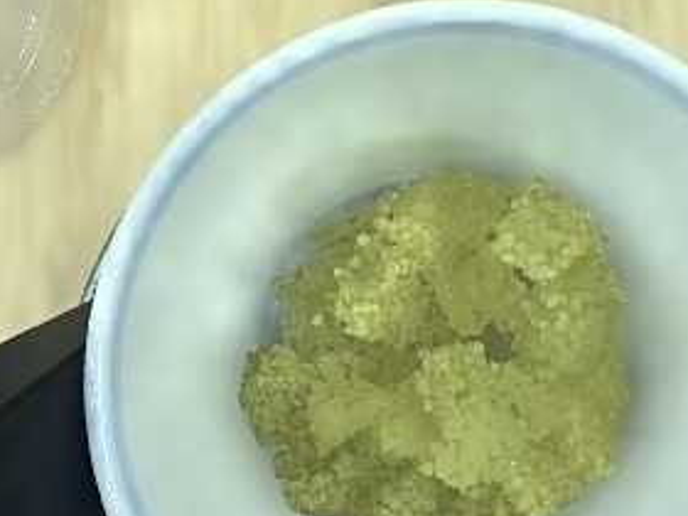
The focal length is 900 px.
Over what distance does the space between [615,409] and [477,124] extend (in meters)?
0.051

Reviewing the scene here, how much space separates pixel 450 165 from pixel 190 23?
0.085 meters

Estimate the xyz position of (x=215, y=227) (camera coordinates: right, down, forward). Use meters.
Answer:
(-0.016, -0.004, 0.111)

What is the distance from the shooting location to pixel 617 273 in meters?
0.140

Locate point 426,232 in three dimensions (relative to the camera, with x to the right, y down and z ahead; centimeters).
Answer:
(1.3, -0.4, 14.4)

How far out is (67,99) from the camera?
0.205m

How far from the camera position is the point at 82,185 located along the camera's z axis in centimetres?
20.4

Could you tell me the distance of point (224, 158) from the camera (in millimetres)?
97

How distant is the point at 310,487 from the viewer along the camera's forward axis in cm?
13.9

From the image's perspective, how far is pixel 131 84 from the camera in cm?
20.5

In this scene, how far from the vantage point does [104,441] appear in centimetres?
8.5

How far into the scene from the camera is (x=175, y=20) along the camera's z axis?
20.5 cm

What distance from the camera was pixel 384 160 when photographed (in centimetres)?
14.5

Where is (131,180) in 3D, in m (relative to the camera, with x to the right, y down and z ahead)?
(-0.047, -0.017, 0.204)
